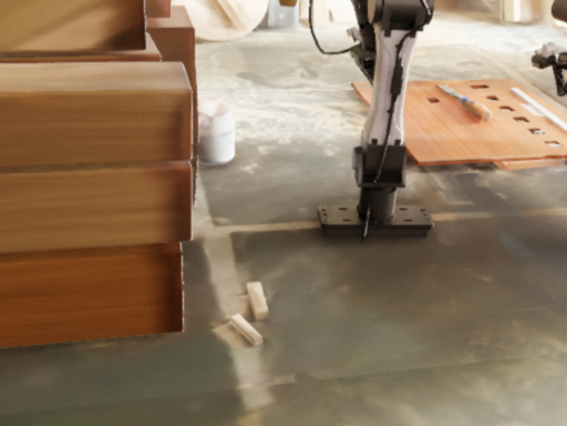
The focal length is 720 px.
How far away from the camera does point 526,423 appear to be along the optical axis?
35.11 inches

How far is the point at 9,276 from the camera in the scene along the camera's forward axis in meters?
0.91

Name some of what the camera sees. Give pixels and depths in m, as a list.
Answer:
- wood block (258, 305): 1.047 m
- long narrow strip (529, 102): 1.819 m

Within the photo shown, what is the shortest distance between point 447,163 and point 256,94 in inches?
22.57

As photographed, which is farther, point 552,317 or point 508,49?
point 508,49

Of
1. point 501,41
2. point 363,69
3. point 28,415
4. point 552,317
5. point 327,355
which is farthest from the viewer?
point 501,41

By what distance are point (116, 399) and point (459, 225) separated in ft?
2.33

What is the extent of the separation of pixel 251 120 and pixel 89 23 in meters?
0.81

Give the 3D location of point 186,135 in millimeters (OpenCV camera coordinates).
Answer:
(-117, -93, 868)

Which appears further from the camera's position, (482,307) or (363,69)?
(363,69)

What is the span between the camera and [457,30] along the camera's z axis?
251.6cm

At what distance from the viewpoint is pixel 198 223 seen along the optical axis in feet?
4.18

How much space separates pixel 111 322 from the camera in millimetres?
973

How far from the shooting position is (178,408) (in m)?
0.88

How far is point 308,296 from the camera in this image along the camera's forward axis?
1099mm

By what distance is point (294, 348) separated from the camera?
99.0 cm

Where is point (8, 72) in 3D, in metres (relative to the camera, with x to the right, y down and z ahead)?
(-0.334, -0.170, 0.873)

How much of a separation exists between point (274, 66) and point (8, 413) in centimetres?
140.4
